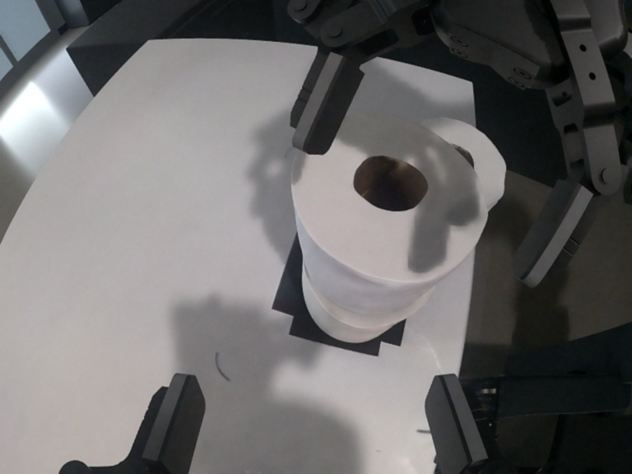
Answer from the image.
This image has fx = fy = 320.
Q: How far off is the spot at pixel [170, 430] from whoever took this picture? Round it. Don't use digits.
A: Eight centimetres.
Q: Tell me the distance between the white toilet paper roll at pixel [421, 219] and the spot at pixel [305, 2]. Round it. Don't use digits.
A: Thirteen centimetres.
Q: Please report the distance between the lens and the white toilet paper roll at pixel [421, 219]. Round it. Don't use digits.
A: Eighteen centimetres.
Q: Please tell me the depth of the spot at pixel [477, 313] as seen from the camera. Round it. Don't use digits.
A: One hundred eight centimetres.
Q: I need the actual distance from the spot at pixel [223, 471] to the spot at pixel [170, 430], not the on-screen one. Round it. Don't use digits.
A: Twenty-nine centimetres.
Q: Is the spot at pixel [119, 457] or the spot at pixel [305, 2] the nearer one?
A: The spot at pixel [305, 2].
Q: Which one is closer up, the spot at pixel [201, 326] or the spot at pixel [528, 30]?
A: The spot at pixel [528, 30].
Q: The spot at pixel [223, 471] is how far from the camera? Round it. Don't use digits.
A: Twenty-eight centimetres.
